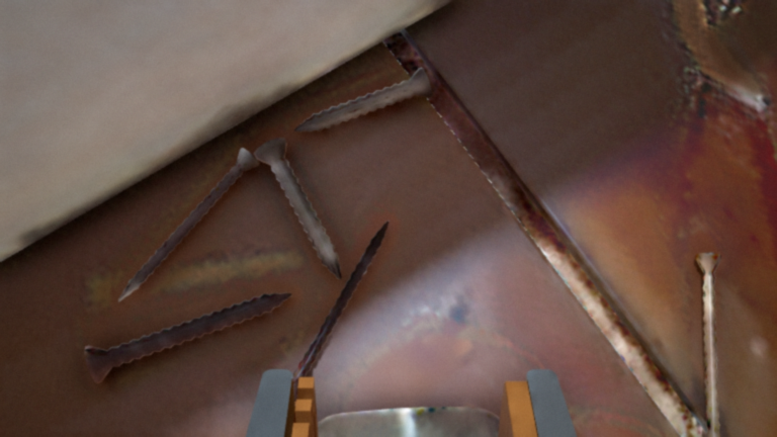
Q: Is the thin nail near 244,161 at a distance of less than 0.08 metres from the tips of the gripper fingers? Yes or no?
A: Yes
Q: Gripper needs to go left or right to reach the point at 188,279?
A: Left
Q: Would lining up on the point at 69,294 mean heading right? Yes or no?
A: No
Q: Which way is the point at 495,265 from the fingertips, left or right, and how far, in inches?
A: Right: 0.6 inches
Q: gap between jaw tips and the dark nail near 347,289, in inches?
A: 1.4 inches
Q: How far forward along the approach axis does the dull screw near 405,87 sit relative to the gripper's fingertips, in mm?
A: 61 millimetres
